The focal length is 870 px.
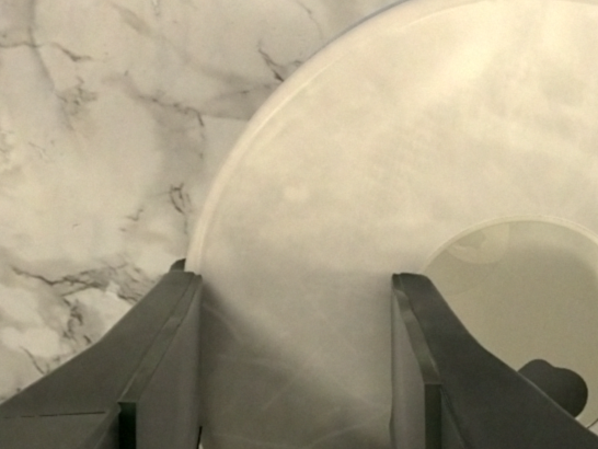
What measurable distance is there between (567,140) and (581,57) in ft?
0.04

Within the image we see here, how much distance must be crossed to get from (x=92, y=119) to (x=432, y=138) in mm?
274

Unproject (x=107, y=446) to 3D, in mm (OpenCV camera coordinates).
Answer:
(-19, 22, 90)

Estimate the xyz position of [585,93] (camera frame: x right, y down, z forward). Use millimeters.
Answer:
(44, -20, 131)

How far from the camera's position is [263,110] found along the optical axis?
0.13m

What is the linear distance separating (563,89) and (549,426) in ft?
0.21

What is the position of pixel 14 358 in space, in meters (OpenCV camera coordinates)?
(-0.128, 0.060, 0.402)

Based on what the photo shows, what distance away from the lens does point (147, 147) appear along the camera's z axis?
1.254 ft

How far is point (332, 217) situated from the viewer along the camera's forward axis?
0.14m

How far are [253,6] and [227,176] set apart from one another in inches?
9.87

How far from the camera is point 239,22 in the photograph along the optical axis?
37.1 centimetres

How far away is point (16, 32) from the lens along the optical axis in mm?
377

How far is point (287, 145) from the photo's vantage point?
0.13 meters

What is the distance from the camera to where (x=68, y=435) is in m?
0.08

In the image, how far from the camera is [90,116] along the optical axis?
1.251 feet

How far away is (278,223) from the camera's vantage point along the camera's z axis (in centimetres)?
13.6

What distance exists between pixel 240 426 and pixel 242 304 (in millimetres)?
20
